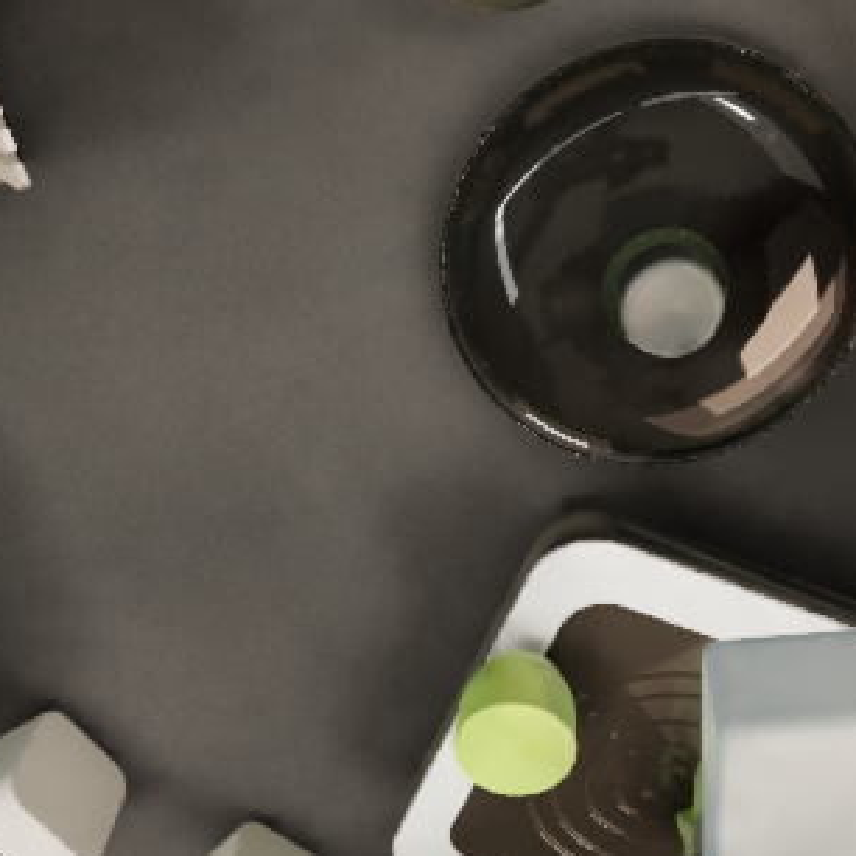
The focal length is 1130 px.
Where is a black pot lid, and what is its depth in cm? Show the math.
Position in the image: (678, 269)
Edge pixels: (500, 409), (817, 92)
Size in the image = √((817 - 500)² + (409 - 92)²) = 448 px
Actual size ≈ 11.2 cm
Distance = focal length · actual size / size in the image = 1130 · 11.2 / 448 = 28.2 cm
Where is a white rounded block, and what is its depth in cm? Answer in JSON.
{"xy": [26, 804], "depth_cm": 35.0}
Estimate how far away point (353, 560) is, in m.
0.354
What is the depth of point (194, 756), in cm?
39.6
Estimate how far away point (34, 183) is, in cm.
29.4
